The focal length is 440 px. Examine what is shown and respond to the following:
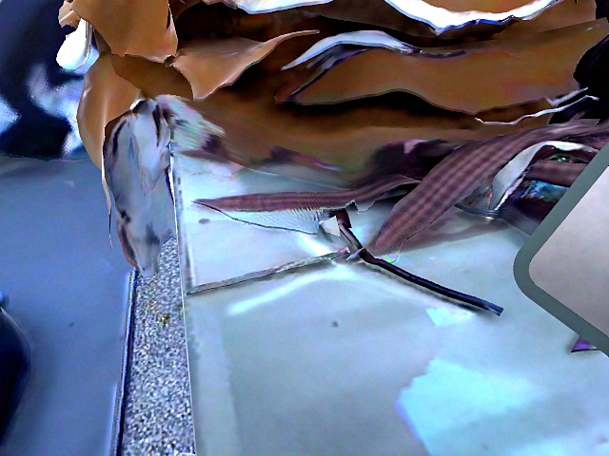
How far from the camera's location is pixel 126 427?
1065mm

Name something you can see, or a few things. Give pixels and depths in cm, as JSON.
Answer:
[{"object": "thin grey-brown strip", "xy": [251, 275], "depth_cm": 37.2}, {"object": "mauve plaid fabric strip", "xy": [469, 160], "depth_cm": 42.2}, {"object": "long maroon strip", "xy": [278, 210], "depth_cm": 44.9}, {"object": "thin black cord", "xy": [416, 278], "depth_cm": 35.3}]

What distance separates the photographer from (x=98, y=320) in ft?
4.46

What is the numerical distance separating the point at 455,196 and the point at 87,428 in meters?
1.07

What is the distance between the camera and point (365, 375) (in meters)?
0.29

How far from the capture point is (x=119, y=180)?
2.504 ft

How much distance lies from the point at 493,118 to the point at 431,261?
19.6 cm

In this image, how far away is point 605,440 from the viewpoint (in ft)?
0.81

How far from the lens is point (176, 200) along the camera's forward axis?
48.3cm

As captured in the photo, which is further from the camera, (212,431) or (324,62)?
(324,62)

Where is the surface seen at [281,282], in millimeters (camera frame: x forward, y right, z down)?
(366, -19, 45)

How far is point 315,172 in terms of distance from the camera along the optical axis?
0.49 meters

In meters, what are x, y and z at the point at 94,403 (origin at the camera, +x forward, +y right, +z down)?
(1.123, -0.530, 0.444)

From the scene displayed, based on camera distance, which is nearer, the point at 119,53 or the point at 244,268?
the point at 244,268

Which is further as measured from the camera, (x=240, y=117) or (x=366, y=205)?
(x=240, y=117)

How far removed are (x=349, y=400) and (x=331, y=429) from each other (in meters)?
0.02

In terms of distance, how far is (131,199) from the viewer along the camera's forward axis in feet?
2.62
